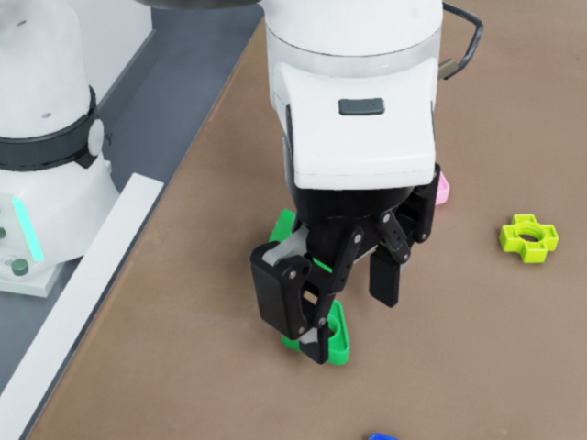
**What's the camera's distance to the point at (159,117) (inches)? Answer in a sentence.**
The distance between the lens and the point at (159,117) is 80.6 inches.

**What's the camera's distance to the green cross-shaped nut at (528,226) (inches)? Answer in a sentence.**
The distance between the lens and the green cross-shaped nut at (528,226) is 27.4 inches.

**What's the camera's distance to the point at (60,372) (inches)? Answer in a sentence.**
The distance between the lens and the point at (60,372) is 37.0 inches.

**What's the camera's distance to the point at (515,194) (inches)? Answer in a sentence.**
The distance between the lens and the point at (515,194) is 29.2 inches.

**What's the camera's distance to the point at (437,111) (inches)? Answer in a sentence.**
The distance between the lens and the point at (437,111) is 32.7 inches.

